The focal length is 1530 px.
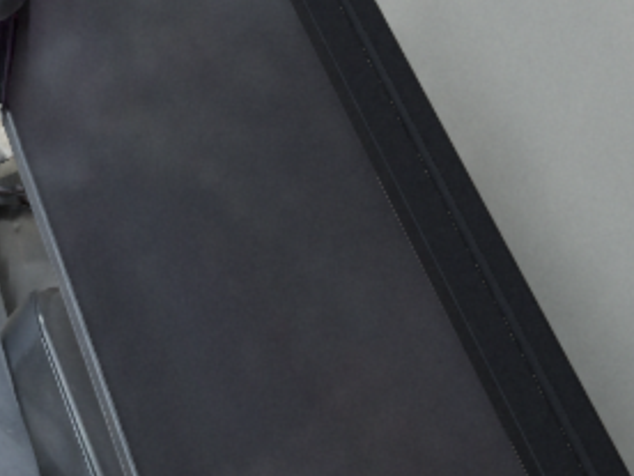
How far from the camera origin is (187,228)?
65.6 centimetres

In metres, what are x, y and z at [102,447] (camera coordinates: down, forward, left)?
(0.116, 0.845, 0.119)

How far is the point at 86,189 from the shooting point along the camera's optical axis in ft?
2.597

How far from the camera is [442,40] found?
0.946 meters

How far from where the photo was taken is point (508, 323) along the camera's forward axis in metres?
0.448

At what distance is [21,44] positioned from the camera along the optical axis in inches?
33.83

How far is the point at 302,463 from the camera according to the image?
1.921 feet

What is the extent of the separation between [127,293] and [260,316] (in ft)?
0.581

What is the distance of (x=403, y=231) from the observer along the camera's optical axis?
1.550 ft

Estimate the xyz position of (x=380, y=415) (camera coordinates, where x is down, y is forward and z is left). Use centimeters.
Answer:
(5.8, 51.3, -2.0)

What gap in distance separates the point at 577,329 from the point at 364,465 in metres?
0.361

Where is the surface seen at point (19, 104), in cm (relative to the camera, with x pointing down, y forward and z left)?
(-7.9, 89.1, 17.6)

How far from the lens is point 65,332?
88.0 cm

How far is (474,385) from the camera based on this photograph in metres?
0.451
